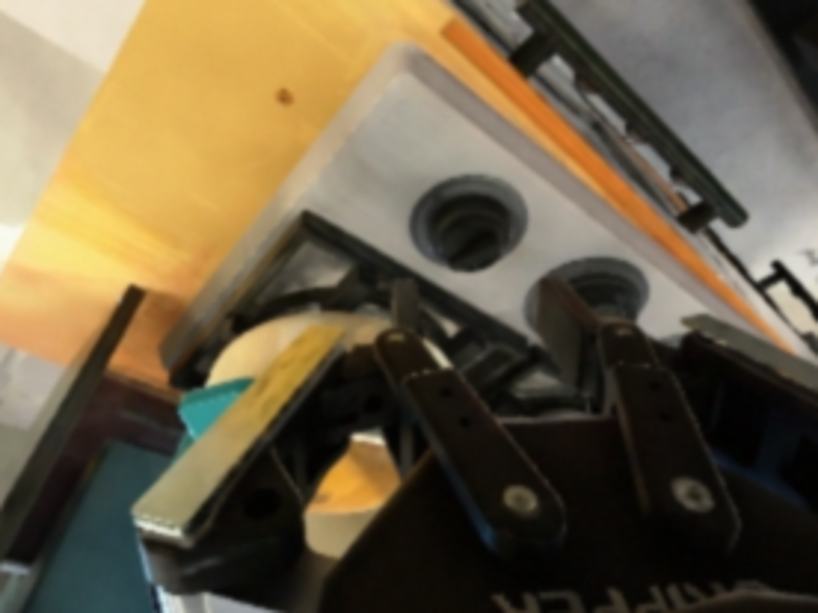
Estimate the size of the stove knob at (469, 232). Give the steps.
Actual span ≈ 3.5 cm
Opposite edges: (426, 232), (512, 232)
Span in the image = 512 − 426 = 86 px
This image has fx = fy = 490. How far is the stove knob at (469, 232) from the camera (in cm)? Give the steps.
Distance from the camera = focal length × actual span / span in the image = 490 × 3.5 / 86 = 19.9 cm
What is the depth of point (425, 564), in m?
0.069
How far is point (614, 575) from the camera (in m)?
0.067
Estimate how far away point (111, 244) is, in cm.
23.4
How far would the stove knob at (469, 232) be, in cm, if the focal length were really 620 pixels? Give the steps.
Distance from the camera = focal length × actual span / span in the image = 620 × 3.5 / 86 = 25.2 cm
